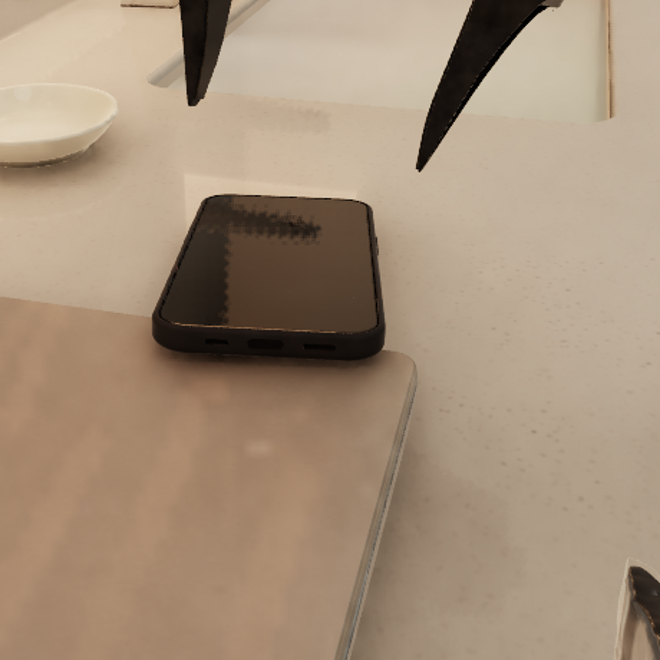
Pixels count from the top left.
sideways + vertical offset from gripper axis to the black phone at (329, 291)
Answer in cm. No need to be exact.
Right: 2 centimetres; down: 10 centimetres.

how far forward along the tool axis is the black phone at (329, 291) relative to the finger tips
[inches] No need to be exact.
About 10 inches.

